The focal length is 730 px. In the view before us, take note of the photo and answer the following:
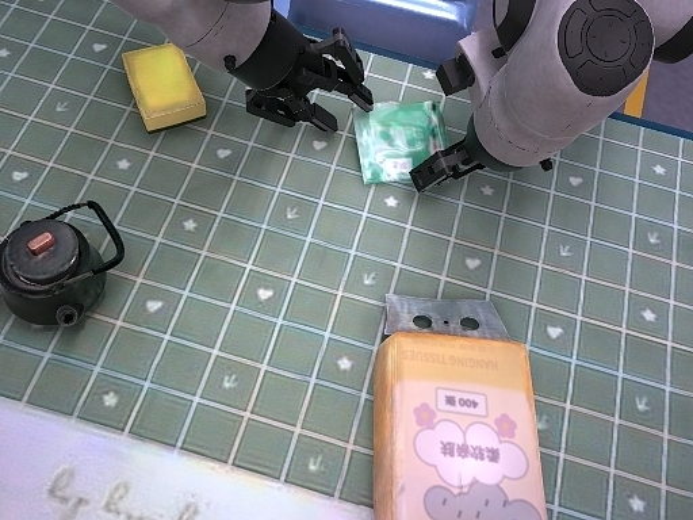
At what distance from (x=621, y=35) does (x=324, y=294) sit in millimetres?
367

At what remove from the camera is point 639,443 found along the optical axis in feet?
2.269

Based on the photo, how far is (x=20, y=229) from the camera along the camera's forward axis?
0.648 m

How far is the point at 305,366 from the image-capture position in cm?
69.4

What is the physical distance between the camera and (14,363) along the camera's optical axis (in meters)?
0.666

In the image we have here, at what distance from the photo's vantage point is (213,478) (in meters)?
0.634

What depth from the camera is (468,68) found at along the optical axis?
0.651 m

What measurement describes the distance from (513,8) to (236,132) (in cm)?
36.9

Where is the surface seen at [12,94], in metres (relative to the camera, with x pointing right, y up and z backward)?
(-0.374, 0.186, -0.816)

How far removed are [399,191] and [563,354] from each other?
0.802 feet

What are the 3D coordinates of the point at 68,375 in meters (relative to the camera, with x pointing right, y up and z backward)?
(-0.254, -0.106, -0.665)

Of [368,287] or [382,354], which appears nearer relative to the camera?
[382,354]

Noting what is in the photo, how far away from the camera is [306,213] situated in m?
0.779

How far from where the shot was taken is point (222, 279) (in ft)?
2.394

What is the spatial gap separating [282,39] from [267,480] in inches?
15.78

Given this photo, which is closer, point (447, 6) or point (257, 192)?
point (257, 192)

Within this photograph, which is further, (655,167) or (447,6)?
(447,6)

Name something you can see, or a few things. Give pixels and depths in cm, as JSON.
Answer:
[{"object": "orange pack", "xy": [463, 454], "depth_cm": 60.9}, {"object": "yellow sponge", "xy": [161, 90], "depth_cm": 80.4}, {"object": "dark grey pot lid", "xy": [33, 257], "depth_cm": 63.4}]
